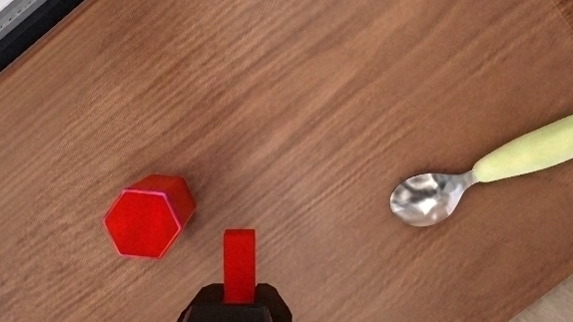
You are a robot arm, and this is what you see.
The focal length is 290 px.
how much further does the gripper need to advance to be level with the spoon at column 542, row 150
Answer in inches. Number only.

0.7

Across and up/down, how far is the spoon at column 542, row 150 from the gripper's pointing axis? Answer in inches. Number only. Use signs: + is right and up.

7.2, 3.2

